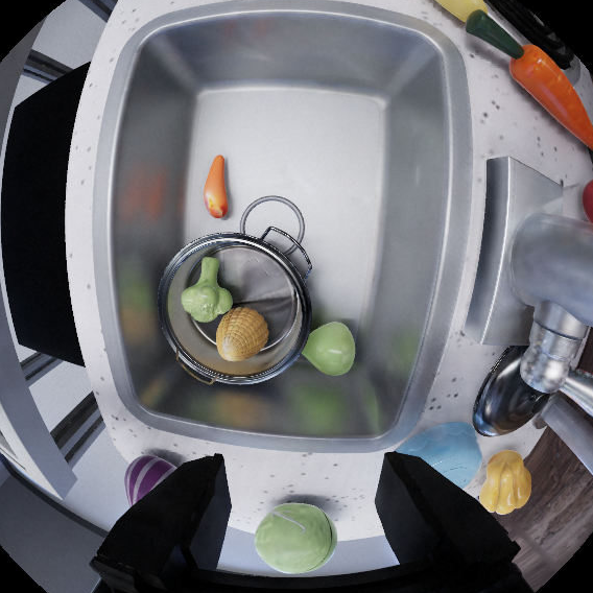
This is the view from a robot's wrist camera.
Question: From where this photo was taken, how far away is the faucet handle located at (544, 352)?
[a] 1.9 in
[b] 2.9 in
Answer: b

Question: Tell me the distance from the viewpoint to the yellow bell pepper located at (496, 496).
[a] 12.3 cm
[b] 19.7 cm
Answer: a

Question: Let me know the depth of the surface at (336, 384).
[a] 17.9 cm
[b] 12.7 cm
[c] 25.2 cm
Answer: a

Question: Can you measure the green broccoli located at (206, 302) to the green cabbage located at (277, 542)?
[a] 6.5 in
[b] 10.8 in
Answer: a

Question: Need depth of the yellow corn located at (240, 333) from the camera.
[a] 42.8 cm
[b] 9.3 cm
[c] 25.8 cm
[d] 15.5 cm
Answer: d

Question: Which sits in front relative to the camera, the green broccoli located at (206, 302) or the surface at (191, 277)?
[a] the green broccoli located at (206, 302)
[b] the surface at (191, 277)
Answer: a

